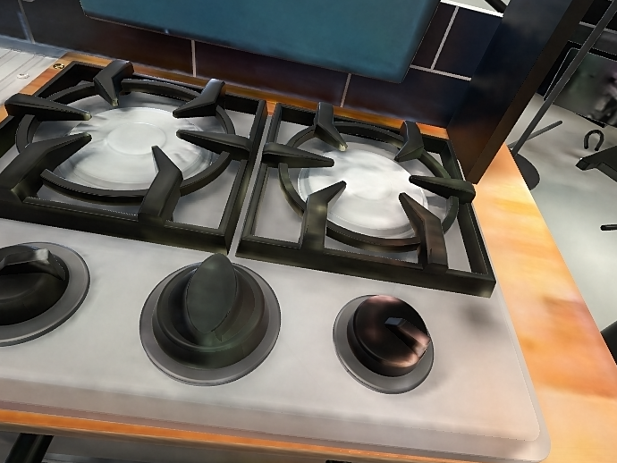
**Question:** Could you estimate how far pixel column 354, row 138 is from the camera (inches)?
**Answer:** Somewhere near 11.2 inches.

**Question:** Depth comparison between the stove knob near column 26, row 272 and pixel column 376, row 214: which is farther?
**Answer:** The more distant is pixel column 376, row 214.

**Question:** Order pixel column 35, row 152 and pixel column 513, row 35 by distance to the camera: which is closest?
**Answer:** Pixel column 35, row 152, by the look of it.

